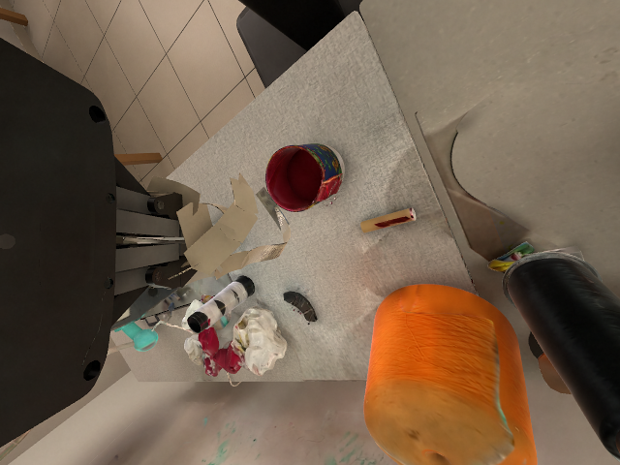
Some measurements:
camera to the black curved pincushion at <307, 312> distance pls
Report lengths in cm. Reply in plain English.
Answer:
Its depth is about 46.0 cm.
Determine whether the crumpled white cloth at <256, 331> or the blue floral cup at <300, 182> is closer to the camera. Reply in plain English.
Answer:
Looks like the blue floral cup.
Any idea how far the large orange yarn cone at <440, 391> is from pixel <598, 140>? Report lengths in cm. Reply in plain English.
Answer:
About 29.4 cm apart.
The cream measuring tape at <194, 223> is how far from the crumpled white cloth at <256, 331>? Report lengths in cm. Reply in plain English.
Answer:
Estimated: 39.7 cm.
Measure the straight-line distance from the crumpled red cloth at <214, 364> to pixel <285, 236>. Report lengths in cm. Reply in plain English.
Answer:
Looks like 42.4 cm.
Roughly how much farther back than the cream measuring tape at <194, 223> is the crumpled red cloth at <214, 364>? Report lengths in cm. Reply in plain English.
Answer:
The crumpled red cloth at <214, 364> is farther by 37.7 cm.
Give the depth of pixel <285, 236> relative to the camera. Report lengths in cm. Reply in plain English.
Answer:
I'd say 22.4 cm.
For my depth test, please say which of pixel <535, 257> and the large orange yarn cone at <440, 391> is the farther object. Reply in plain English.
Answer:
It would be pixel <535, 257>.
